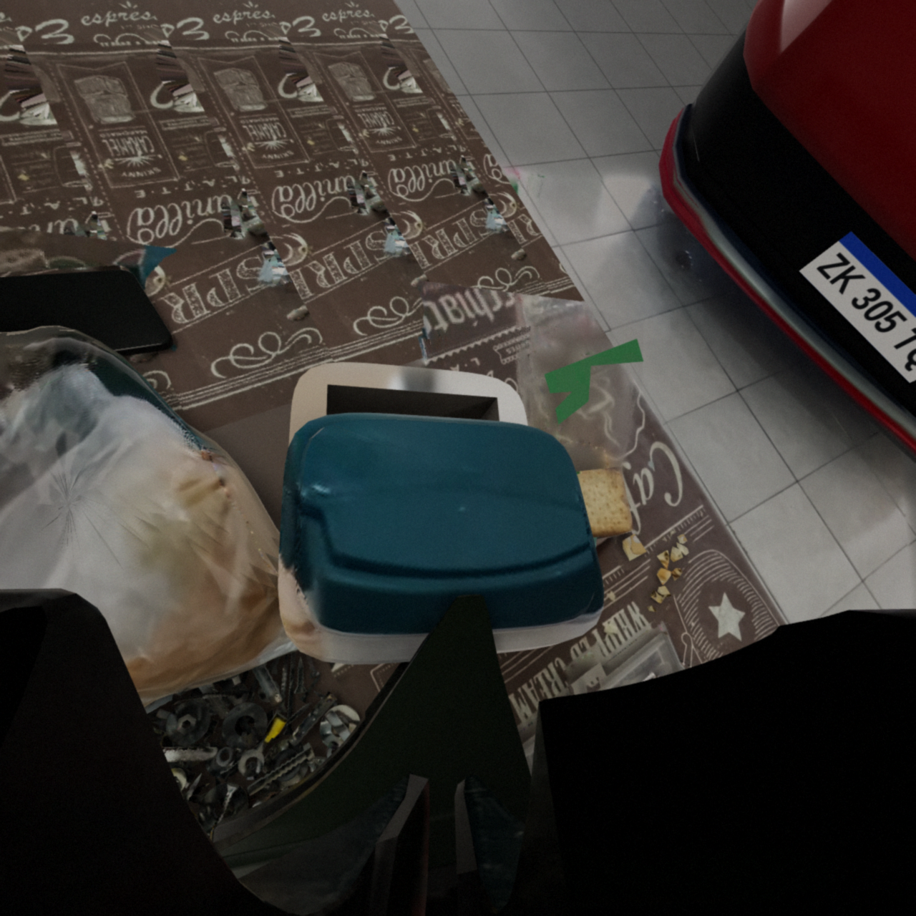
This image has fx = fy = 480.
[request] Robot, how far forward along the gripper's axis is the spot at pixel (163, 339) from your fingertips? Tell me briefly.
[reply] Roughly 11.3 in ahead of the tips.
[request] I'm aiming for the spot at pixel (188, 619): left or right from here? Tell me briefly.
[reply] For the spot at pixel (188, 619), it's left.
[request] would 3 in of forward travel leave the gripper short of the spot at pixel (38, 449)
(Y/N)
[reply] Y
